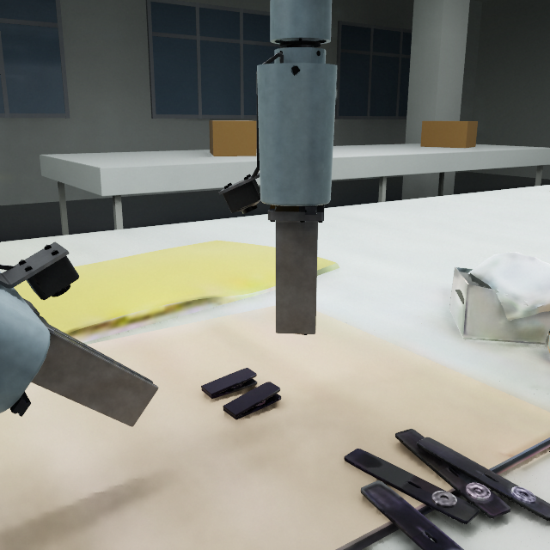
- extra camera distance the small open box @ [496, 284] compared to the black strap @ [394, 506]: 11.7 inches
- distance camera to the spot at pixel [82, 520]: 13.5 inches
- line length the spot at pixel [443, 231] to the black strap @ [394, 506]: 39.0 inches
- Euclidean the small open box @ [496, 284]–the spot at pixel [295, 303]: 12.7 inches
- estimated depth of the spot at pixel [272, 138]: 13.6 inches
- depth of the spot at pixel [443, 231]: 49.9 inches
